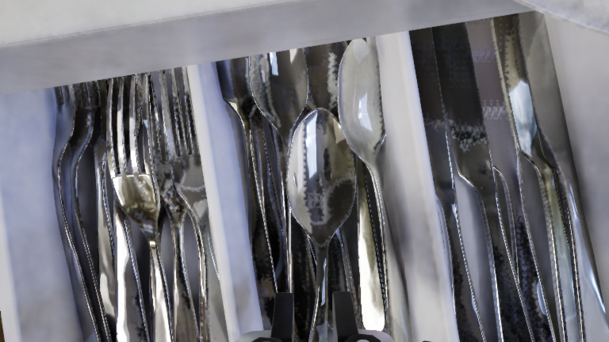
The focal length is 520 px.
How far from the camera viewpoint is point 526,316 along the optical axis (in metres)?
0.26

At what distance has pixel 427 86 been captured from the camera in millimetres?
270

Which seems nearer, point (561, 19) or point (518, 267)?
point (561, 19)

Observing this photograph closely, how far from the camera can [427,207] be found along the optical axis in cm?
22.2

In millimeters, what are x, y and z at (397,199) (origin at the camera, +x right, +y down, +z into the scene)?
(46, 14, 257)

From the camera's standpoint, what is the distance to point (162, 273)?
25.8cm

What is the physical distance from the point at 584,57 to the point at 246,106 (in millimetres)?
164

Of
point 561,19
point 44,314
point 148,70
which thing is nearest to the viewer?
point 561,19

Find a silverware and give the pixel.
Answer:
(493, 85)

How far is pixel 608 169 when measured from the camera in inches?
9.62

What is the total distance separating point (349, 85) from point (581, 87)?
114mm

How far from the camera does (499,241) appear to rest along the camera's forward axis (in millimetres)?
263

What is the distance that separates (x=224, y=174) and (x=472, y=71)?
0.14 m

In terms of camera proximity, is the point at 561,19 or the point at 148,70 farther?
the point at 148,70

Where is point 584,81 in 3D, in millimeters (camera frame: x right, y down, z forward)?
(135, -43, 251)

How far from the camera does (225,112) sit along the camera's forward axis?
0.829ft

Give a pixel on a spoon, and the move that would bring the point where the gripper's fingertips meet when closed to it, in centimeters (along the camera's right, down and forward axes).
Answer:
(311, 199), offset (0.0, -4.5, 4.6)

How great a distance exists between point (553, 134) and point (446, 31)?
76 mm

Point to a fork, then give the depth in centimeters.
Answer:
[85, 308], 26.1 centimeters

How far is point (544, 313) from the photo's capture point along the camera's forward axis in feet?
0.86

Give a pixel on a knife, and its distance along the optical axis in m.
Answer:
[466,95], 0.269 m
